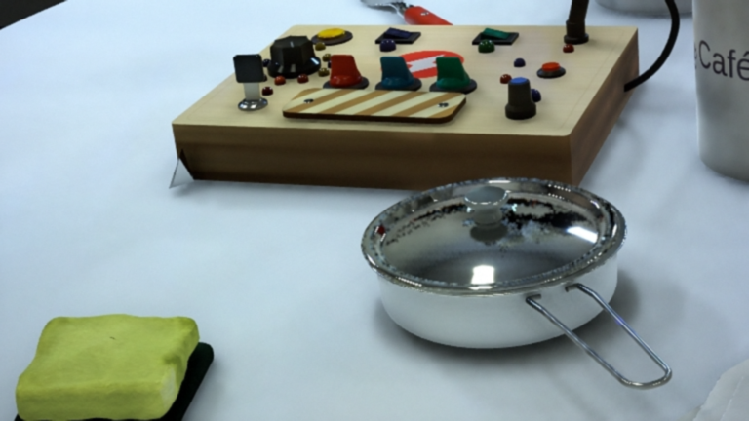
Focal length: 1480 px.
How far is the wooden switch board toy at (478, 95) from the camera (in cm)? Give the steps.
Real span ~ 21.5 cm
Endpoints: (194, 103), (632, 92)
Apparent span = sqrt((632 - 194)**2 + (103 - 92)**2) = 438 px
Depth = focal length * real span / apparent span = 1480 * 21.5 / 438 = 72.6 cm
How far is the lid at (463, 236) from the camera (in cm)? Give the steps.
Real span ~ 9.7 cm
Endpoints: (360, 246), (620, 223)
Apparent span = sqrt((620 - 360)**2 + (246 - 223)**2) = 261 px
Depth = focal length * real span / apparent span = 1480 * 9.7 / 261 = 55.0 cm
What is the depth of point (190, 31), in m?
0.942
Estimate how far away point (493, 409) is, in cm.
49.6
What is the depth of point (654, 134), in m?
0.698
